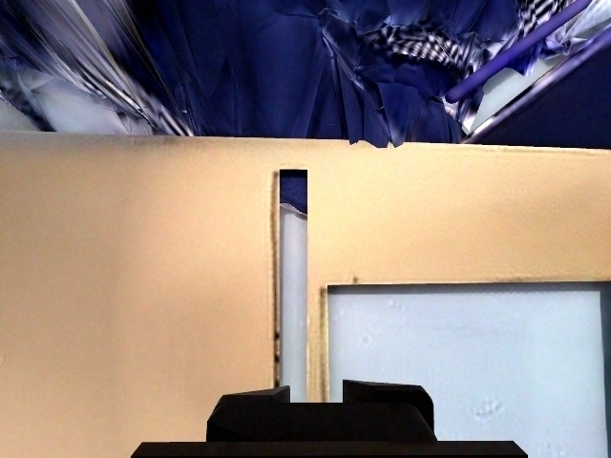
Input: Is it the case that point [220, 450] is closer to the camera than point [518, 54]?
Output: yes
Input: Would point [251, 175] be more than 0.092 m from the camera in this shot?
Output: yes
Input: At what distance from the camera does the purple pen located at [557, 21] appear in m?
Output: About 0.217 m.
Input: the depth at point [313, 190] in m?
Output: It's 0.211 m away.
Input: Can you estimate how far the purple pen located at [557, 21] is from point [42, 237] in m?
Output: Around 0.379 m.
